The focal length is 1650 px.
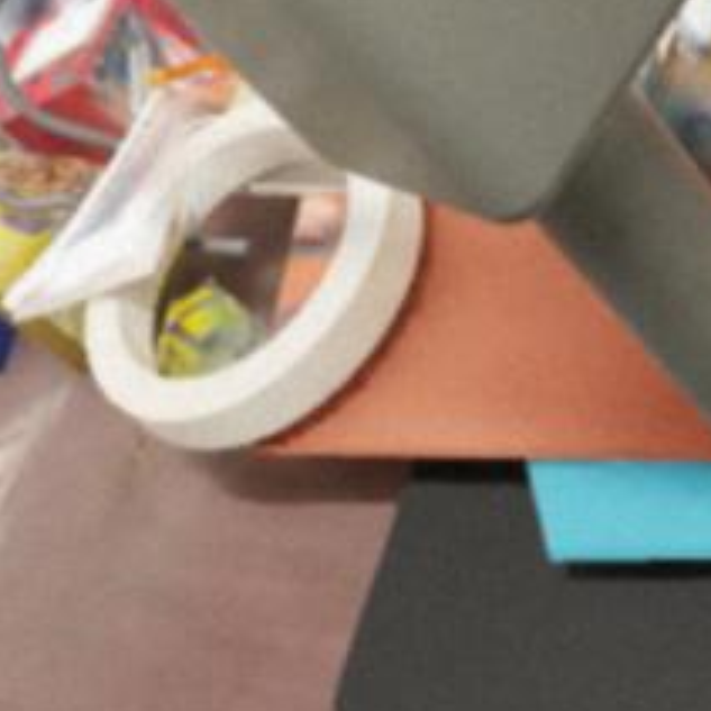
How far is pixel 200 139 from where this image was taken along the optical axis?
48.5 centimetres

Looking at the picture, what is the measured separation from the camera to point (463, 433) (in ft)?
1.328

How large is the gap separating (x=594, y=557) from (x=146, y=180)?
0.187 meters

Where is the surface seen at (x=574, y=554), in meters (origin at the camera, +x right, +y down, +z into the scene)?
(0.048, 0.044, 0.380)

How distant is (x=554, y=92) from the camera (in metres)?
0.242

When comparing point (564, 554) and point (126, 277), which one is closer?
point (564, 554)

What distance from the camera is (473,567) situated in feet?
1.348

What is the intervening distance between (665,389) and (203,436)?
121 millimetres

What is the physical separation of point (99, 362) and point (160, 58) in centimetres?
18.3

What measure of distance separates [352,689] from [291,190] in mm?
147

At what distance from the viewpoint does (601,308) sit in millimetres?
401

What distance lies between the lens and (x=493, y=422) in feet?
1.317

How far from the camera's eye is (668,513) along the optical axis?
37.1 cm

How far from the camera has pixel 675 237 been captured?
0.290 metres

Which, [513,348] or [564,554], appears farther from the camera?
[513,348]

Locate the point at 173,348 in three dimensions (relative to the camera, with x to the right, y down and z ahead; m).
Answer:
(-0.053, -0.002, 0.485)
